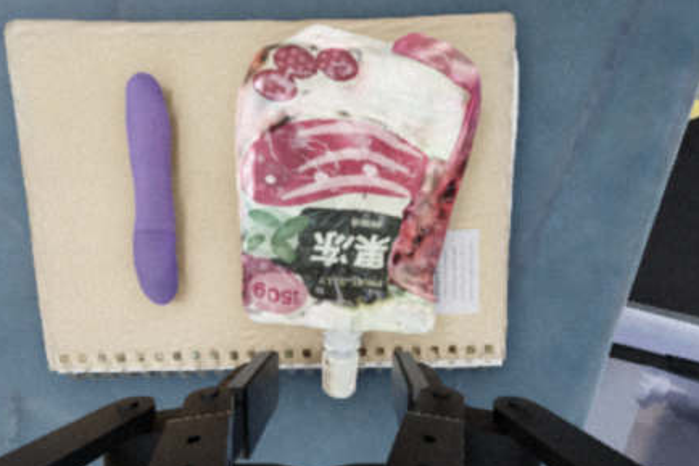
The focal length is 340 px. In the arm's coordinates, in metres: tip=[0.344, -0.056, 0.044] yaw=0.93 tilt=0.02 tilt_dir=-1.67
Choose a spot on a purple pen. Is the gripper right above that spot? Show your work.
Purple pen: pixel (142, 86)
Going straight down, the gripper lands at: (336, 370)
Offset right in the image ≈ -0.075 m
Offset up in the image ≈ 0.114 m
Image right, in the arm's axes = (cos(yaw), sin(yaw)) = (cos(0.93), sin(0.93)) = (0.598, 0.802)
Image up, in the arm's axes = (-sin(yaw), cos(yaw)) = (-0.802, 0.598)
Move = offset right * image right + offset up * image up = -0.075 * (0.598, 0.802) + 0.114 * (-0.802, 0.598) = (-0.136, 0.008) m
Target = tip + move = (0.344, -0.056) + (-0.136, 0.008) = (0.208, -0.048) m
Distance to move = sqrt((-0.136)^2 + 0.008^2) = 0.136 m
Lined up (within 0.02 m)? 0.136 >= 0.02, so no
